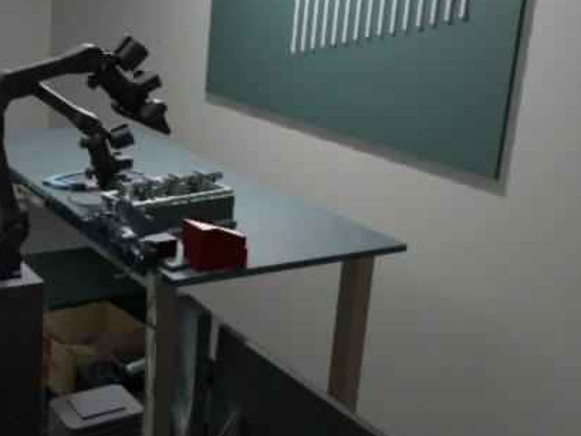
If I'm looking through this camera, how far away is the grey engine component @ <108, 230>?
Around 2.11 metres
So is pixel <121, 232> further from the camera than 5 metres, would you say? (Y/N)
N
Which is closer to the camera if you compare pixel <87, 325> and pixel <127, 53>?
Pixel <127, 53>
